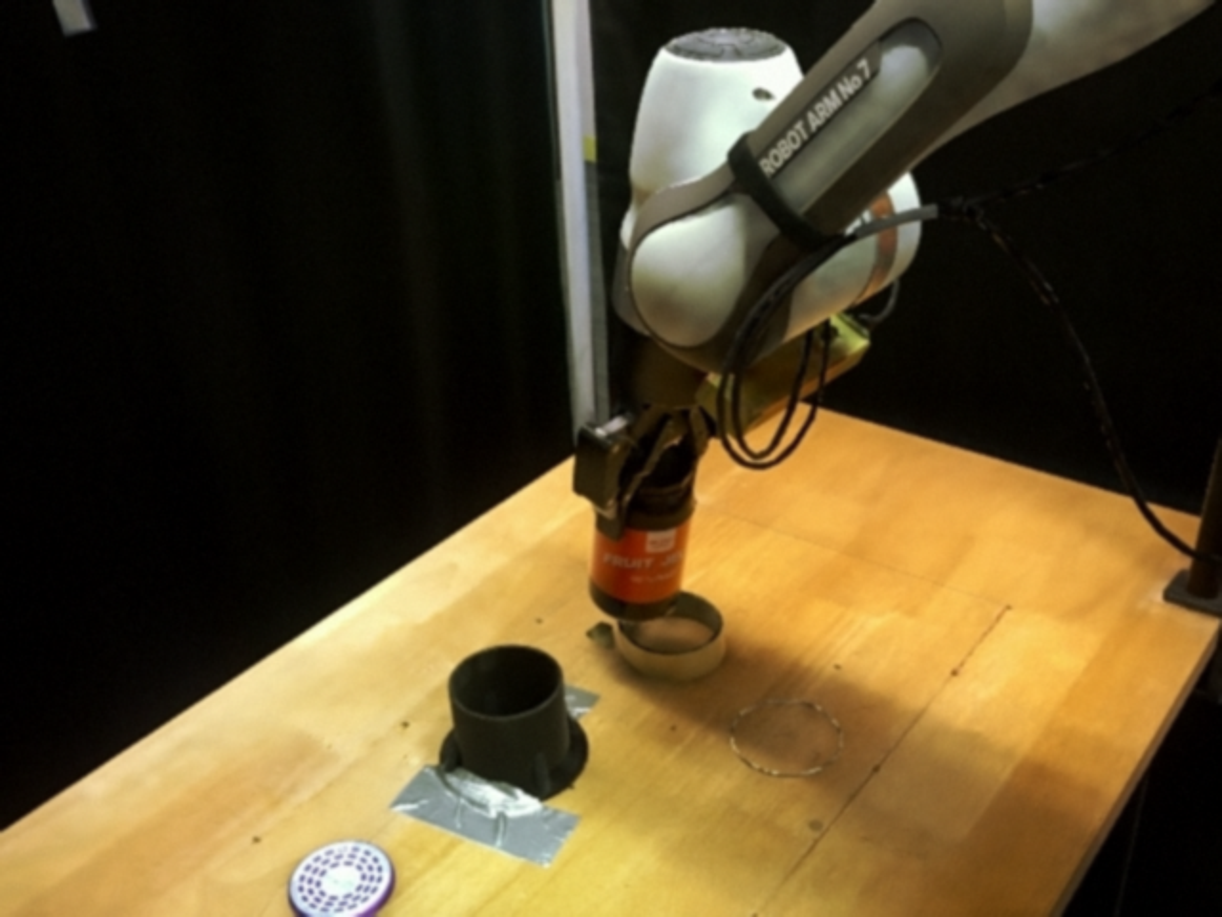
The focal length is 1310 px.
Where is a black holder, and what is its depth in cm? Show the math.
Location: (539, 738)
Endpoints: (510, 785), (526, 645)
Apparent span = sqrt((526 - 510)**2 + (785 - 645)**2) = 141 px
True span ~ 9.8 cm
Depth = focal length * true span / apparent span = 1310 * 9.8 / 141 = 91.0 cm
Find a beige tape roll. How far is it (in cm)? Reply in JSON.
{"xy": [680, 671], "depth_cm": 99.1}
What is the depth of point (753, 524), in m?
1.183
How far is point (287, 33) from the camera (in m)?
1.204
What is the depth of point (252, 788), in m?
0.912
